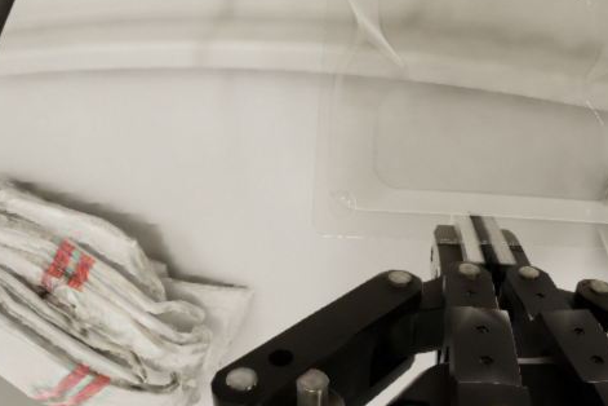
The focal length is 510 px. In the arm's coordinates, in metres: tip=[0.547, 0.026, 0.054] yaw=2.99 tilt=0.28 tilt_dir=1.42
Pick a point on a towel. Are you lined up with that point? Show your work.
Towel: at (84, 378)
Going straight down, the gripper lands at: (443, 107)
Error right in the picture: about -0.204 m
Error up in the picture: about -0.136 m
Picture right, in the arm's axes = (cos(yaw), sin(yaw)) = (cos(2.99), sin(2.99)) = (-0.989, 0.151)
Picture up, in the arm's axes = (-sin(yaw), cos(yaw)) = (-0.151, -0.989)
Move = error right * picture right + error up * picture up = -0.204 * (-0.989, 0.151) + (-0.136) * (-0.151, -0.989) = (0.222, 0.104) m
Goal = tip + move = (0.547, 0.026) + (0.222, 0.104) = (0.769, 0.130) m
Length of the move = sqrt(0.222^2 + 0.104^2) = 0.245 m
Lined up (within 0.02 m)? 0.245 >= 0.02, so no
